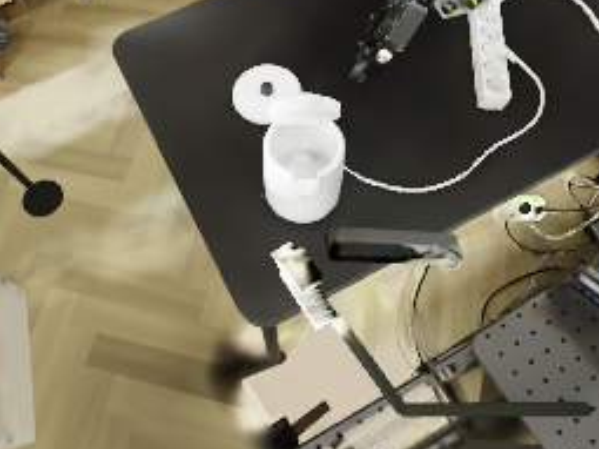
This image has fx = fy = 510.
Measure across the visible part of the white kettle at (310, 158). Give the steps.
Physical size: about 12.1 cm
Edge pixels: (263, 158), (344, 158)
Size in the image = 344 - 263 = 81 px
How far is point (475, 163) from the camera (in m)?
0.902
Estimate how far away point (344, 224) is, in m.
0.882
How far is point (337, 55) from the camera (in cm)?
103.5
